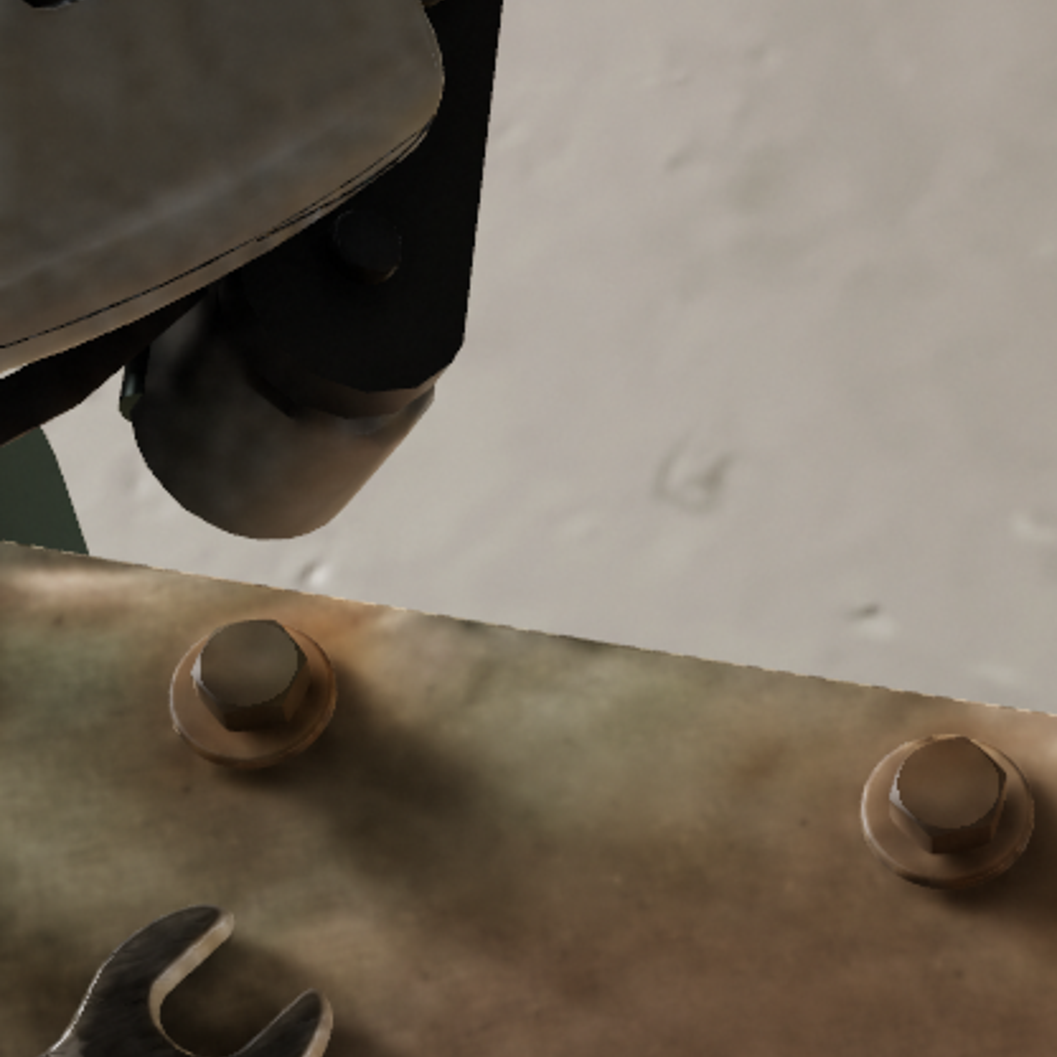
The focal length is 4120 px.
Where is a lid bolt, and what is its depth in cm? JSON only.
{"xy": [268, 659], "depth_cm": 57.9}
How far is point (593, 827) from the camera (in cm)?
57.2
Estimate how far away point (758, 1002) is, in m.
0.56
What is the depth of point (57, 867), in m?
0.57
